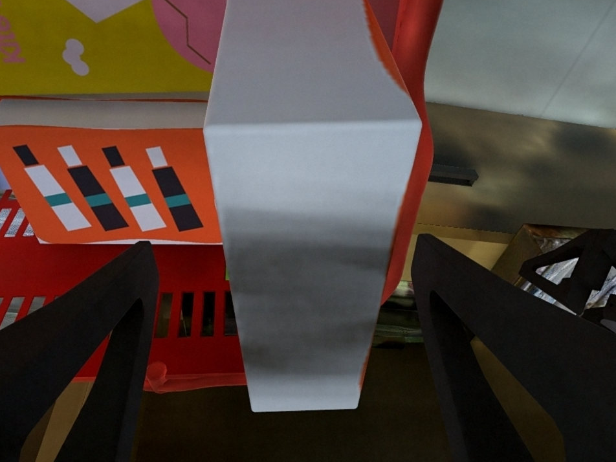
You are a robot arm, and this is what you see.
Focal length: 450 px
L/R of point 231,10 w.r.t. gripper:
left
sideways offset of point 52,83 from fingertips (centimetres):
left by 14.8
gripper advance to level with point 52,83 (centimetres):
20.1
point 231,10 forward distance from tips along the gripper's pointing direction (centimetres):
2.7
